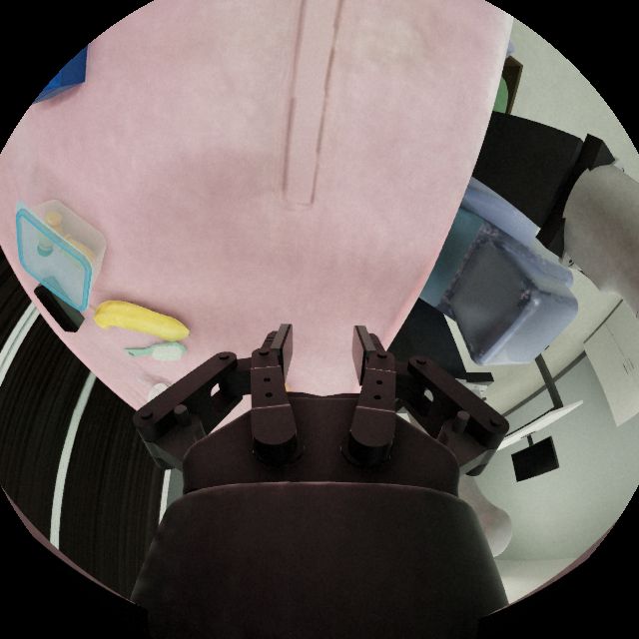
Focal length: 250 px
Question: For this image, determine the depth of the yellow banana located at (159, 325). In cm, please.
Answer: ~30.1 centimetres

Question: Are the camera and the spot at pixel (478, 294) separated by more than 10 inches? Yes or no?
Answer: yes

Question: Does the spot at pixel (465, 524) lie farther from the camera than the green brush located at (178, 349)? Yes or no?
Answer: no

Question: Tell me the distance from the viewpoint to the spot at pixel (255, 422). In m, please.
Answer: ~0.062 metres

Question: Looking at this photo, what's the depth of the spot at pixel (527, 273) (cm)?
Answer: ~30.2 centimetres

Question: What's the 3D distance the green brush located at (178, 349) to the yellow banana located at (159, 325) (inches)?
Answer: ~3.5 inches

